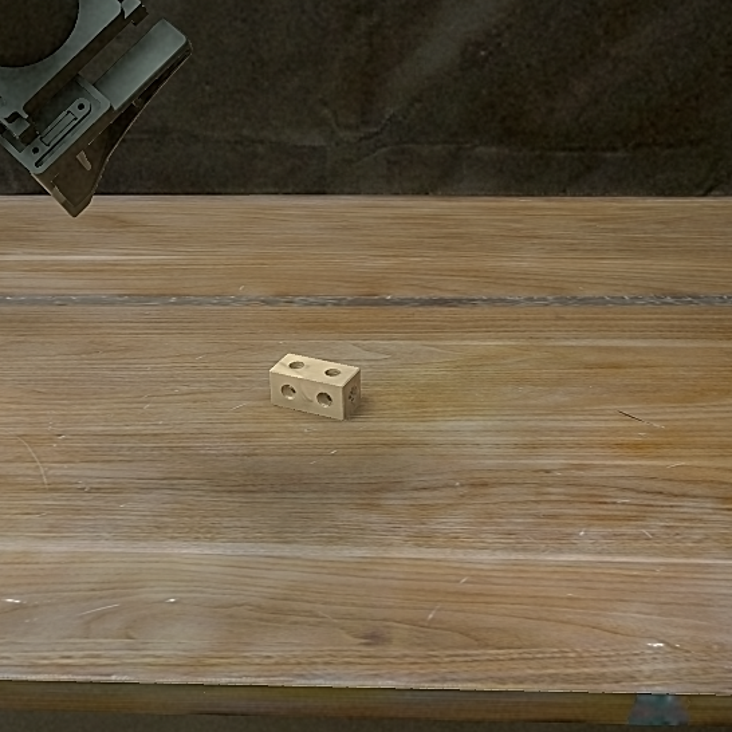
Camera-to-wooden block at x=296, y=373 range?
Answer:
83.1 cm
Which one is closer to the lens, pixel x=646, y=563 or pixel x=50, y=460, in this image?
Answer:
Pixel x=646, y=563
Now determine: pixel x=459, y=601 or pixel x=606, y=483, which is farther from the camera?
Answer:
Pixel x=606, y=483
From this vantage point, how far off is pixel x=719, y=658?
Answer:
60.1 cm
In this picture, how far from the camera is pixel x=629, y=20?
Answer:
115.7 cm
